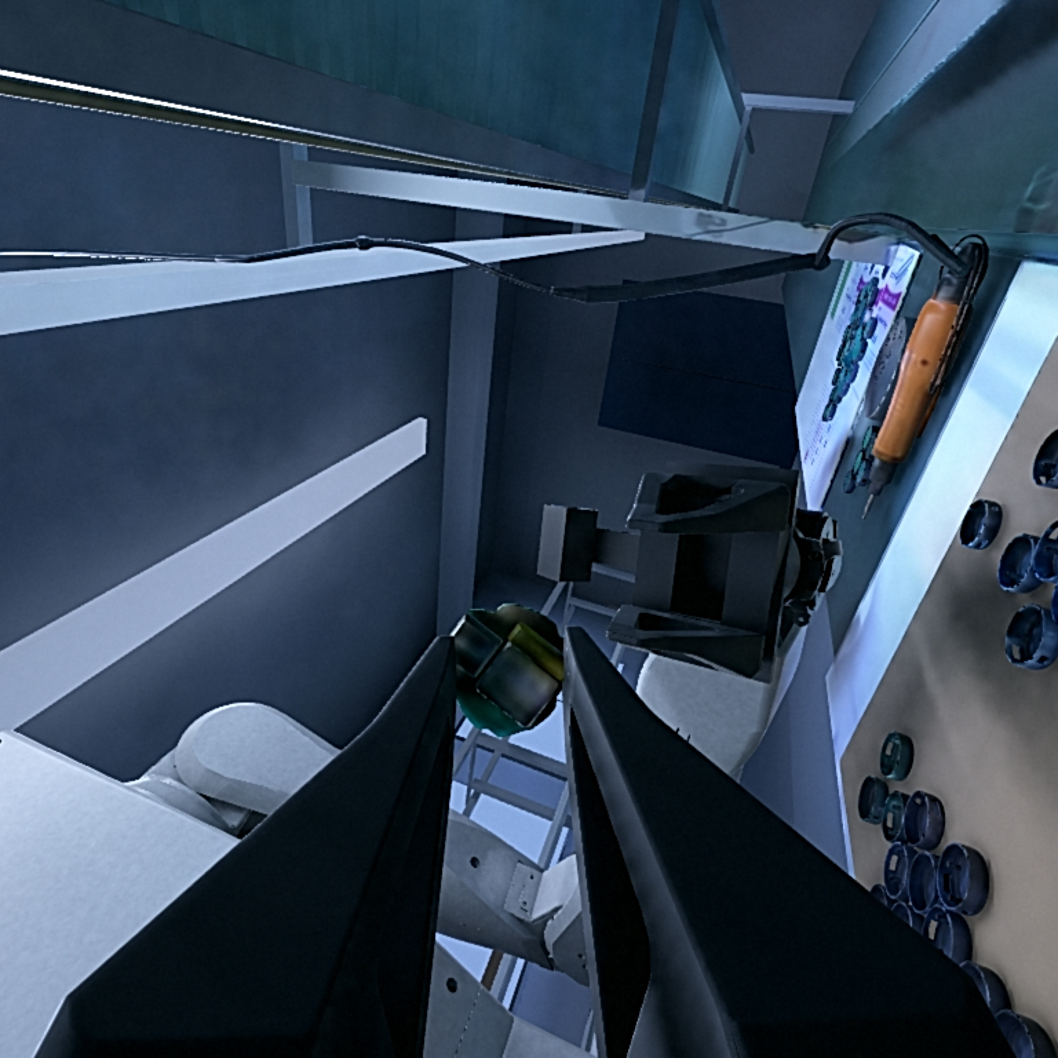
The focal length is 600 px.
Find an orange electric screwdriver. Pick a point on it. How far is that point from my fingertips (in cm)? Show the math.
Where the fingertips would meet: pixel (508, 657), depth: about 11.6 cm
Orange electric screwdriver: pixel (898, 433), depth: about 55.5 cm
Ahead = object depth - fingertip depth = 55.5 - 11.6 = 43.9 cm
Right of the fingertips: about 34.9 cm
Down from the fingertips: about -11.3 cm
Straight-line distance = sqrt(ahead^2 + right^2 + down^2) = sqrt(43.9^2 + 34.9^2 + (-11.3)^2) = 57.2 cm
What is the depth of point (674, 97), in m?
1.205
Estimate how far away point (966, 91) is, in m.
0.743
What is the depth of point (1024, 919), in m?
0.245
